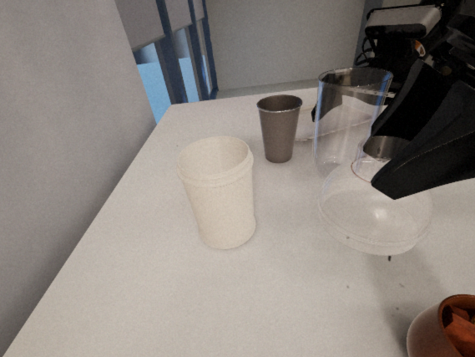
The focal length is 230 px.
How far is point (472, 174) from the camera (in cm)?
12.7
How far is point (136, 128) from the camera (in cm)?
73.3
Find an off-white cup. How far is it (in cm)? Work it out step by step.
Location: (201, 172)
Edge pixels: (214, 136), (217, 248)
Size in the image = sqrt((217 - 214)^2 + (248 - 136)^2) = 112 px
Actual size: about 16.8 cm
Distance = focal length * actual size / size in the image = 230 * 16.8 / 112 = 34.5 cm
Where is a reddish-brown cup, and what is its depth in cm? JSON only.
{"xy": [432, 338], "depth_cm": 17.9}
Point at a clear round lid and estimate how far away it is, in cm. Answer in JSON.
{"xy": [406, 221], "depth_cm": 16.0}
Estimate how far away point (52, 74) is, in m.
0.428
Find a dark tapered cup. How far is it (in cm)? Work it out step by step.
Location: (282, 137)
Edge pixels: (279, 94), (279, 163)
Size in the image = 163 - 94 = 69 px
Actual size: about 14.4 cm
Distance = focal length * actual size / size in the image = 230 * 14.4 / 69 = 48.0 cm
